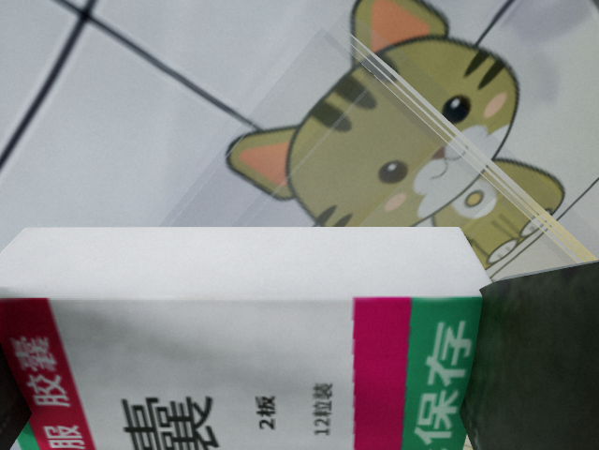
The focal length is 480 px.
Input: Distance of the surface at (120, 431) relative to the surface at (357, 325), in inches? Answer in JSON.
Output: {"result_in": 1.7}
Input: Distance of the surface at (340, 230) relative to the surface at (23, 282), in inches? Answer in JSON.
Output: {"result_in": 1.9}
Input: Distance of the surface at (15, 241) relative to the surface at (255, 307), in inches? Answer in JSON.
Output: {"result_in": 1.7}
Input: Please tell me the depth of the surface at (347, 423) as seen from the camera. I need it in inches. Answer in JSON.
Output: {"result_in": 3.0}
Input: how far away is the surface at (120, 431) from the camera in this shot
I need it in inches. Answer in JSON.
Output: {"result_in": 3.1}
Input: Please tell me the depth of the surface at (15, 241) as seen from the camera. I need it in inches. Answer in JSON.
Output: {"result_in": 3.1}
Input: Would you say the surface at (23, 282) sits under 1 inch away from the camera? Answer in JSON.
Output: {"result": false}
